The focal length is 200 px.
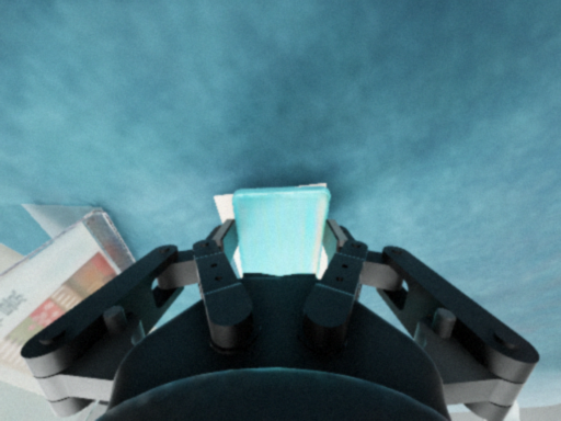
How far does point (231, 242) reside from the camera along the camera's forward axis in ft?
0.440

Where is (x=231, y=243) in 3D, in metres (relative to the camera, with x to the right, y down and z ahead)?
(-0.032, 0.022, 0.134)

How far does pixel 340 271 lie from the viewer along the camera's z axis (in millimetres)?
76

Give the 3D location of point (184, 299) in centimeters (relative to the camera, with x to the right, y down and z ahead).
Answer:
(-11.8, 11.0, 24.9)

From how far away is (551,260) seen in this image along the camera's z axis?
0.199 meters

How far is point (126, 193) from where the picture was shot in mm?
155

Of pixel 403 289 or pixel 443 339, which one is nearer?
pixel 443 339

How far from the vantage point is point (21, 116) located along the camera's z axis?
0.122 metres

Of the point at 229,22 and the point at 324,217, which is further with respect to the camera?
the point at 324,217

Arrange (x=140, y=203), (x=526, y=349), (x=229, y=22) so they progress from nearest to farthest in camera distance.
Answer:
(x=526, y=349)
(x=229, y=22)
(x=140, y=203)

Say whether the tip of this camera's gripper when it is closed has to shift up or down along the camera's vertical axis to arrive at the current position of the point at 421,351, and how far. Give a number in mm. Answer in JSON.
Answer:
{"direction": "down", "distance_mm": 22}

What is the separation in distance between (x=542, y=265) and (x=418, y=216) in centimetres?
16.5

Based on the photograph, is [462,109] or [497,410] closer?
[497,410]

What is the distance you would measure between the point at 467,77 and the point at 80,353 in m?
0.201

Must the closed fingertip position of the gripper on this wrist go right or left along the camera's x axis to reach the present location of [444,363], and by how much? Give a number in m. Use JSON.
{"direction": "right", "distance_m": 0.046}

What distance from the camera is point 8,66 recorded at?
10.7 centimetres

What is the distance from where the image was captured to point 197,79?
110 millimetres

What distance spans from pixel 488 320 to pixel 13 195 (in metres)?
0.292

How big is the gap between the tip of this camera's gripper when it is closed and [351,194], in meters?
0.061

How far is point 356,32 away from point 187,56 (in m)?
0.086

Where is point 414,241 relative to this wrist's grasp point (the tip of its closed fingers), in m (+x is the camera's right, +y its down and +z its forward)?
(0.123, 0.013, 0.033)

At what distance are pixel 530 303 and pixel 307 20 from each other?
38.9 cm

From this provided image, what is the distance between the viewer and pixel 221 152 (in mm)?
135

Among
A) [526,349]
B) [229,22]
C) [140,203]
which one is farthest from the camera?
[140,203]

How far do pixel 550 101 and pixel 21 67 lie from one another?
0.294 m

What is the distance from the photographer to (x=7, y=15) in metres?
0.096

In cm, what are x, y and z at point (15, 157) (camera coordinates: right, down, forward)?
(-18.2, -3.7, 13.8)
